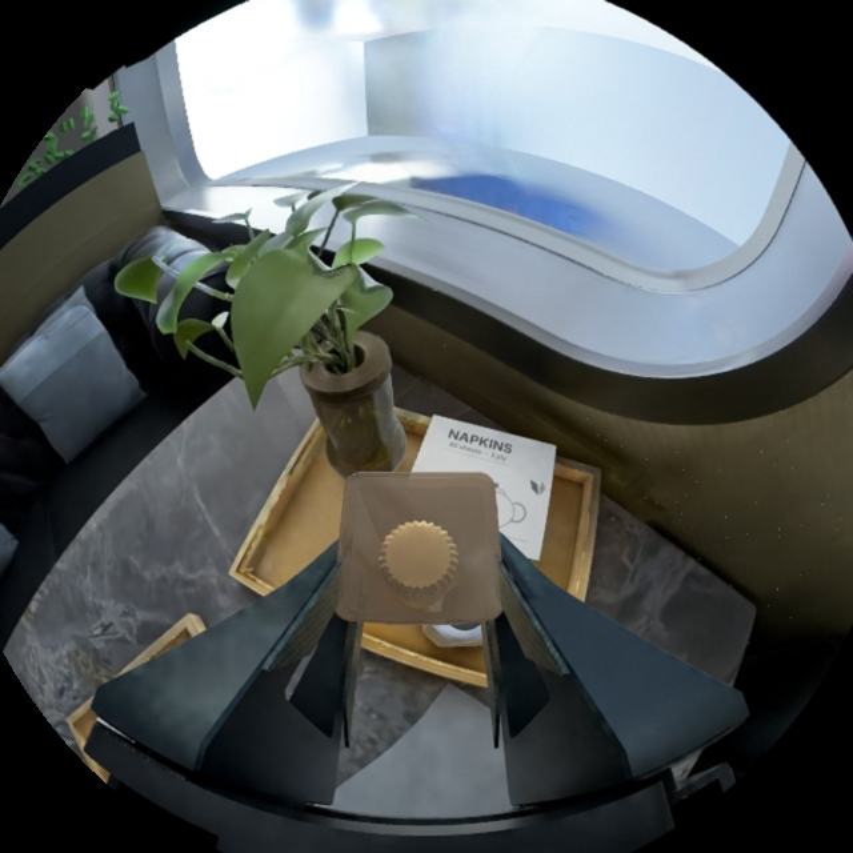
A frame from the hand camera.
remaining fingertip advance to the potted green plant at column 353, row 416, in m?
0.133
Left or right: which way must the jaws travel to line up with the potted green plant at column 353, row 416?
left
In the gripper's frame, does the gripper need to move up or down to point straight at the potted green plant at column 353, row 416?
down
